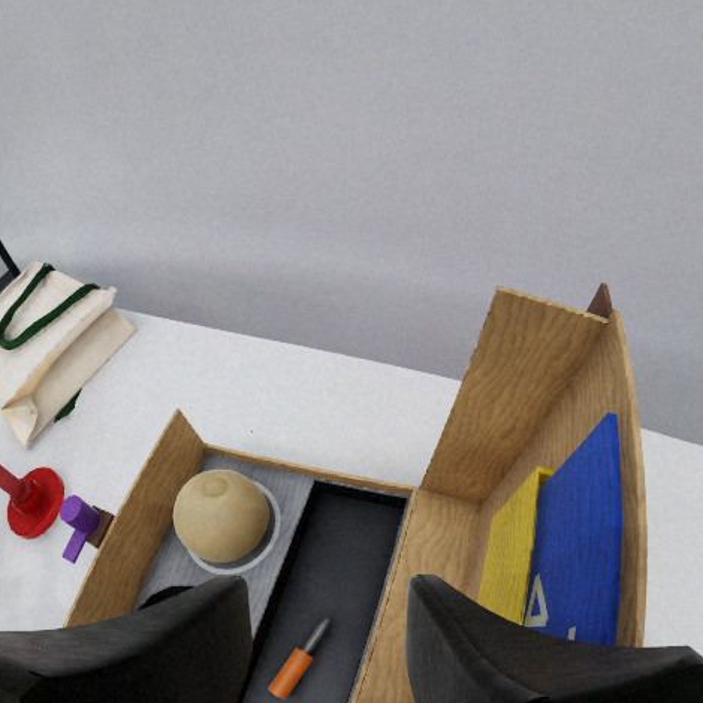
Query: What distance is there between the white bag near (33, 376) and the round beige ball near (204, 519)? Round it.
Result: Straight line: 36 cm.
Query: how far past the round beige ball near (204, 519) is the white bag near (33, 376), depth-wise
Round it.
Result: Close to 18 cm.
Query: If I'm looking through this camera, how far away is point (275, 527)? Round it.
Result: It's roughly 29 cm from the lens.
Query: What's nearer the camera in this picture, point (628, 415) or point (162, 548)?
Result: Should be point (628, 415).
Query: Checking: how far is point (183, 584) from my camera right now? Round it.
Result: I'd say 27 cm.
